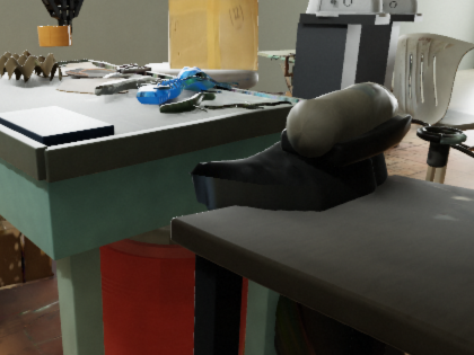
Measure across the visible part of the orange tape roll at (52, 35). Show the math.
True span ≈ 7.7 cm
Opposite edges: (38, 36), (71, 36)
Span in the image = 71 - 38 = 33 px
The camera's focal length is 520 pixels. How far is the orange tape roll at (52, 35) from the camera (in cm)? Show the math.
Depth = focal length × true span / span in the image = 520 × 7.7 / 33 = 121.3 cm
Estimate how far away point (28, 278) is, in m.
1.71
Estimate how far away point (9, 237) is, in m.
1.62
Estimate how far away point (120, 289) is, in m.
0.95
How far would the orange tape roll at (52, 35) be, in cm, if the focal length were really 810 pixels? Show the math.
Depth = focal length × true span / span in the image = 810 × 7.7 / 33 = 189.0 cm
